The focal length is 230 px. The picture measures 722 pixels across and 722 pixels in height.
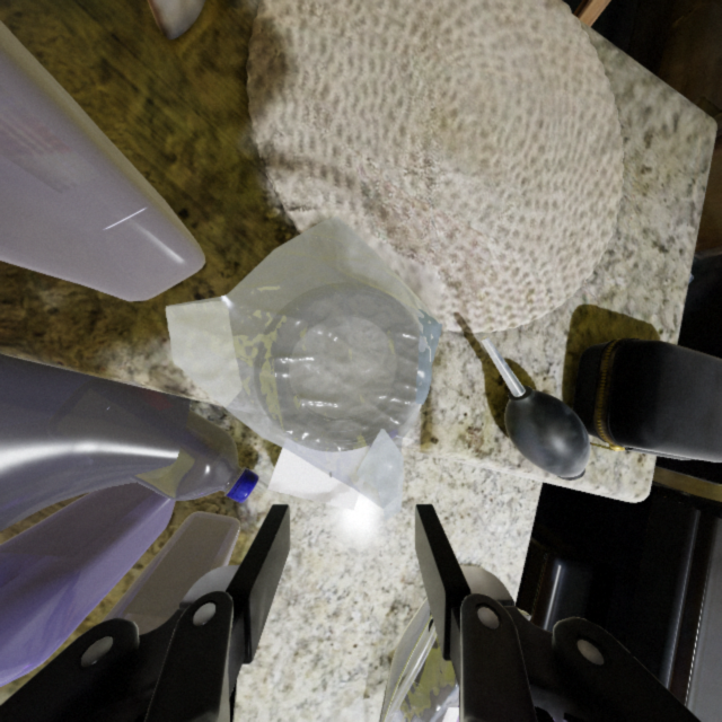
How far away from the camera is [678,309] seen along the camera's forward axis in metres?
0.271

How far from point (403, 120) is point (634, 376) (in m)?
0.292

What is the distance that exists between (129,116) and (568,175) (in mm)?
382

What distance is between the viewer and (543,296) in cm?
22.6

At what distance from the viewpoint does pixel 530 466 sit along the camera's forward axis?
0.745 feet

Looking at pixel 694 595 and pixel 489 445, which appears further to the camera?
pixel 694 595

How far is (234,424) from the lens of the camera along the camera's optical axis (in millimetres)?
279

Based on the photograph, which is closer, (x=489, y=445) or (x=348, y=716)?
(x=489, y=445)

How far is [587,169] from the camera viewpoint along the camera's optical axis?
0.239 metres

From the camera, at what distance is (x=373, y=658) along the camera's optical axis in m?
0.310

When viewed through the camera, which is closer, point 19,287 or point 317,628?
point 19,287

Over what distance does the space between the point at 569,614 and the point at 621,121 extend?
1.353m

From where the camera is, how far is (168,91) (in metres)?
0.168

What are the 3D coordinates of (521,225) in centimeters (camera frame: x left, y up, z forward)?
(-15.5, 13.1, 22.2)

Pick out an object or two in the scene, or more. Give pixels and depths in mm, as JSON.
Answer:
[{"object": "translucent plastic bag", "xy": [302, 355], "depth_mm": 154}, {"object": "clear bottle", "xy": [211, 472], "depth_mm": 223}, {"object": "round woven placemat", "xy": [389, 88], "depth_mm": 197}]

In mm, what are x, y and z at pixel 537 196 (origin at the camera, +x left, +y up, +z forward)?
(-174, 162, 226)

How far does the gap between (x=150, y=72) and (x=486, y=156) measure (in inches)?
10.80

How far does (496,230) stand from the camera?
216mm
